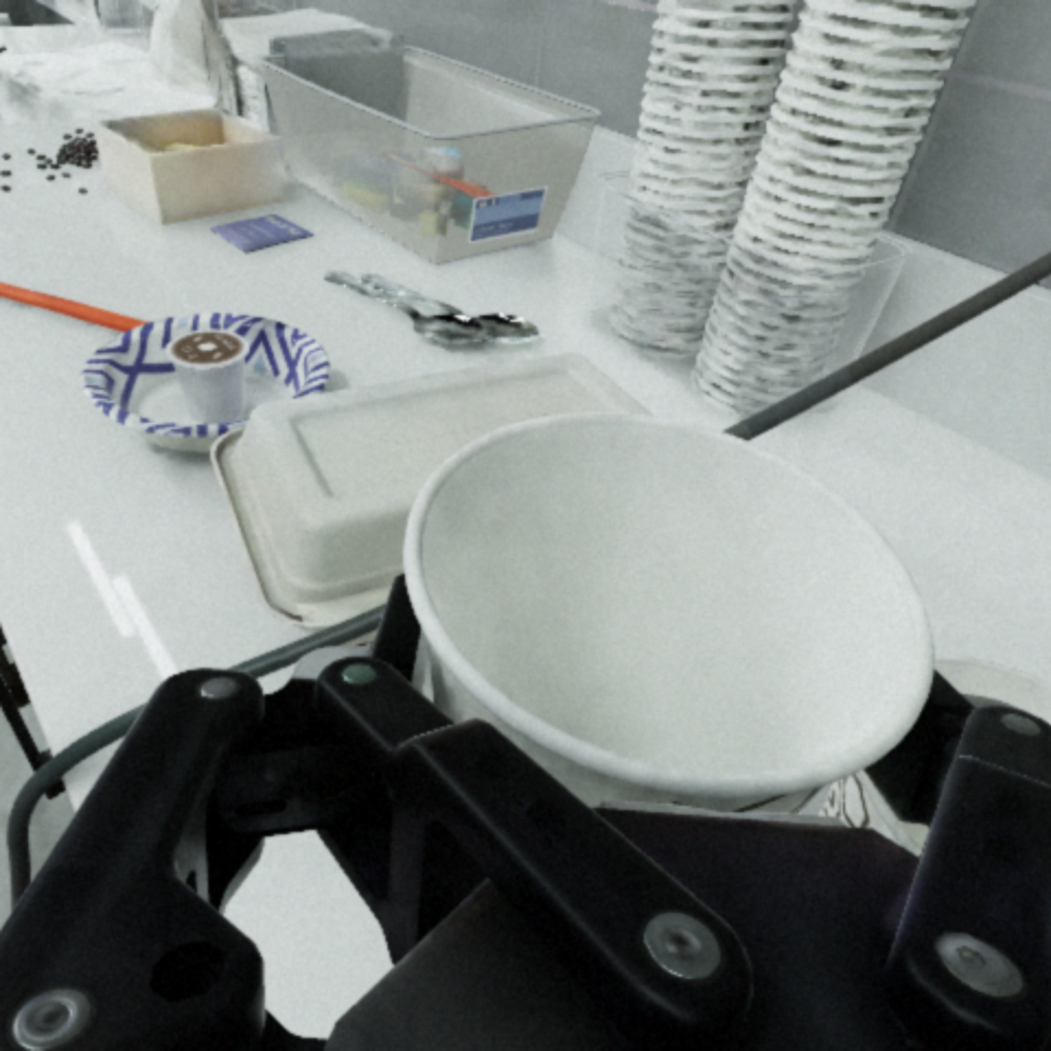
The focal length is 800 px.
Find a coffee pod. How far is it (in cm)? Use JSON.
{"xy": [206, 377], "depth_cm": 48.3}
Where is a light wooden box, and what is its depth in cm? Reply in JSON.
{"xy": [189, 189], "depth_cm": 76.5}
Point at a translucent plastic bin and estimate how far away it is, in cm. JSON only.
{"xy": [434, 206], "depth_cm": 69.1}
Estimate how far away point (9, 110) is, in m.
1.029
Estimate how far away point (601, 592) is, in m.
0.191
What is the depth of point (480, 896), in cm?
8.2
